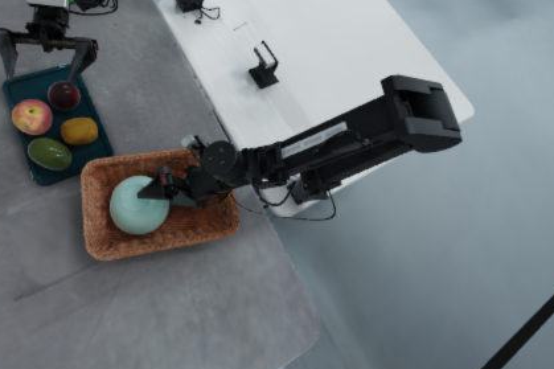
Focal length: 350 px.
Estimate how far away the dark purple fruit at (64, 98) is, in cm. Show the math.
True span: about 6.1 cm
Edge pixels: (64, 81), (64, 109)
Apparent span = 109 - 81 = 28 px
Depth = focal length * true span / apparent span = 350 * 6.1 / 28 = 76.2 cm
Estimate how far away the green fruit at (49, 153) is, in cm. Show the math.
True span: about 5.8 cm
Edge pixels: (43, 166), (56, 140)
Apparent span = sqrt((56 - 43)^2 + (166 - 140)^2) = 29 px
Depth = focal length * true span / apparent span = 350 * 5.8 / 29 = 70.0 cm
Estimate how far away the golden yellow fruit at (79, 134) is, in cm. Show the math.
True span: about 5.5 cm
Edge pixels: (79, 118), (79, 144)
Apparent span = 144 - 118 = 26 px
Depth = focal length * true span / apparent span = 350 * 5.5 / 26 = 74.0 cm
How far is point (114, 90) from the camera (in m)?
0.829
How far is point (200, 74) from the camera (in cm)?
90.3
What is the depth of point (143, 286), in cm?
67.4
